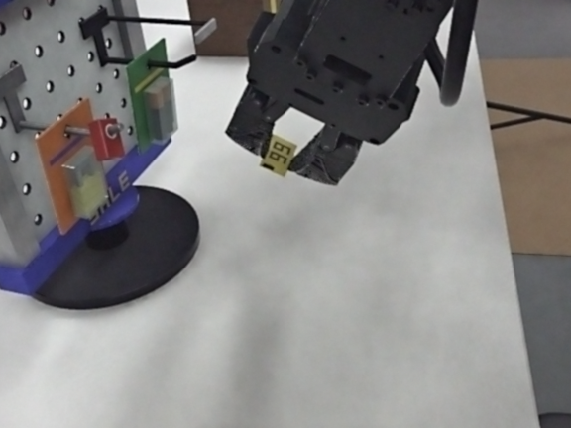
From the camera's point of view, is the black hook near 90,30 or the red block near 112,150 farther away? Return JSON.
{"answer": "black hook"}
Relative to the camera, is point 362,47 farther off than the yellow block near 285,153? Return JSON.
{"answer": false}
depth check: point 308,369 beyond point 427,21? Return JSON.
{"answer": true}
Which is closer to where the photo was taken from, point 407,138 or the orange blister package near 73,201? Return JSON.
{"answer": "orange blister package near 73,201"}
